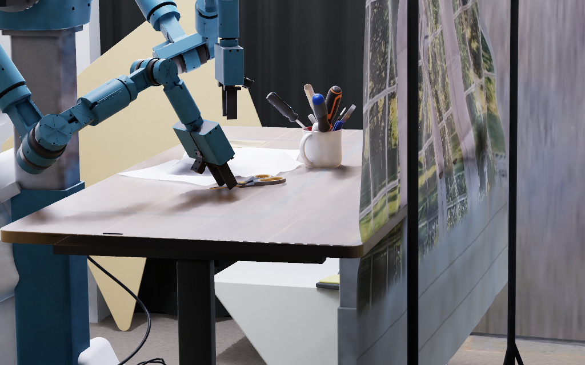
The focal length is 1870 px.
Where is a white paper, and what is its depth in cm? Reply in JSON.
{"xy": [267, 166], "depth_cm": 439.1}
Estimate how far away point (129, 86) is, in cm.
398.7
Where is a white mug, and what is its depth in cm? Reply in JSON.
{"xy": [321, 150], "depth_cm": 440.9}
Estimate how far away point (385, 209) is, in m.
3.784
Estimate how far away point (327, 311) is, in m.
5.747
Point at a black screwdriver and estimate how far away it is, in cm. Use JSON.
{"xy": [280, 106], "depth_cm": 439.9}
